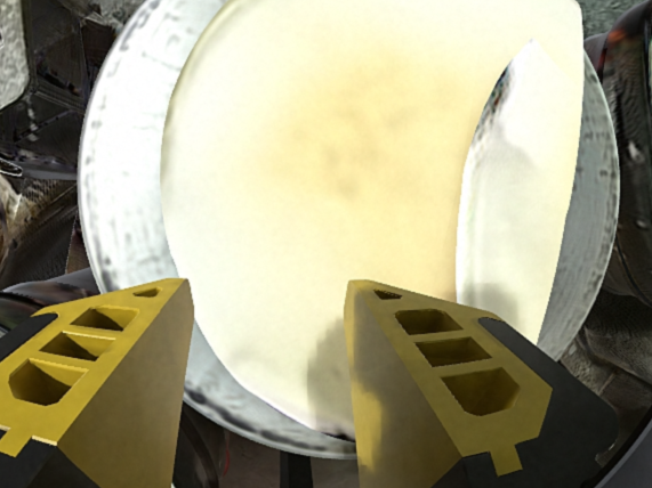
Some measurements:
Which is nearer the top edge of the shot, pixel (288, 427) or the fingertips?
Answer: the fingertips
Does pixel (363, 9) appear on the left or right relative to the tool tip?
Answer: right
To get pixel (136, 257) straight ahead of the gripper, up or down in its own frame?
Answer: down
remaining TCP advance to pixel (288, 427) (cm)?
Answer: 4.3 centimeters
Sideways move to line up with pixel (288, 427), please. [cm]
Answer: right by 1.1 centimeters
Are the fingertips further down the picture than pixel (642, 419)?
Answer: no
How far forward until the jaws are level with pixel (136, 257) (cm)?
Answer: 10.2 centimeters
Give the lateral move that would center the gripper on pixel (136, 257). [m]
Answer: left by 0.083 meters
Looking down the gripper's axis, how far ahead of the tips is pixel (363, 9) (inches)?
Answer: 6.9 inches
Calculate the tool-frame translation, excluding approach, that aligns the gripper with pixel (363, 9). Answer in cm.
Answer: right by 5.6 centimeters and up by 6.5 centimeters
